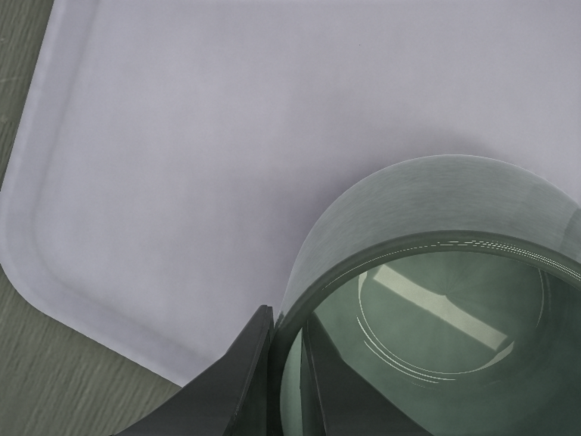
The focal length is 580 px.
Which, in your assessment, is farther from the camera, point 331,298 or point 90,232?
point 90,232

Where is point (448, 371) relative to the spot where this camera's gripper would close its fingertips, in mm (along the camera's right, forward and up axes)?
(55, 55, -31)

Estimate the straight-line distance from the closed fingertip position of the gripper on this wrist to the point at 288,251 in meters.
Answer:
0.088

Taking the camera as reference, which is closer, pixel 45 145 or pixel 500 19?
pixel 500 19

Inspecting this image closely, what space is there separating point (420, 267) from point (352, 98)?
0.066 m

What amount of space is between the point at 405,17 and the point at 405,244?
11.8cm

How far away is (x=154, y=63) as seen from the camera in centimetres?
22.2

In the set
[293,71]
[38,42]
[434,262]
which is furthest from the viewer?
[38,42]

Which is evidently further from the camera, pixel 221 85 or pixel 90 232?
pixel 90 232

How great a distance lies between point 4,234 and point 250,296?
107 millimetres

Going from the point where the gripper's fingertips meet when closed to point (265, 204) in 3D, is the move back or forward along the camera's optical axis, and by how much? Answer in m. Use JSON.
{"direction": "forward", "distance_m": 0.085}

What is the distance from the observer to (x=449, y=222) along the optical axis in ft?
0.367

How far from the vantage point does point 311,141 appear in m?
0.216

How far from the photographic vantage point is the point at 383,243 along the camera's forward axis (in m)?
0.111

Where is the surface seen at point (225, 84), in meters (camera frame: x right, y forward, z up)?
(-0.024, 0.218, 0.050)

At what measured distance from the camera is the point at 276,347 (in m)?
0.120

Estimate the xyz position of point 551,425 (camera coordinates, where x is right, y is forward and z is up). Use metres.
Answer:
(0.076, 0.170, -0.060)

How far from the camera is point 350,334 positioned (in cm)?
19.8

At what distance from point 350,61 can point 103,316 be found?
5.76 inches

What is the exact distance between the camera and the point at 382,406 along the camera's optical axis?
0.084 m

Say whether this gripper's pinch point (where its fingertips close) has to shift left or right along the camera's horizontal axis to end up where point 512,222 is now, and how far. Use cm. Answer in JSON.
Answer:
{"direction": "right", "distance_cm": 4.5}

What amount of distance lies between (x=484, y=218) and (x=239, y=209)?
0.129 meters

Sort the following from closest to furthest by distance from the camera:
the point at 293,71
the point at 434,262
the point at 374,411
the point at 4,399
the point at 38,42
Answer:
the point at 374,411 < the point at 434,262 < the point at 293,71 < the point at 38,42 < the point at 4,399

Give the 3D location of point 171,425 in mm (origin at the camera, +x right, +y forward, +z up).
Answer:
(-16, 76, -27)

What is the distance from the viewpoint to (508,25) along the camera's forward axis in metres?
0.193

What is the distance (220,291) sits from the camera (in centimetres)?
23.9

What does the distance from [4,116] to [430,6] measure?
0.177 meters
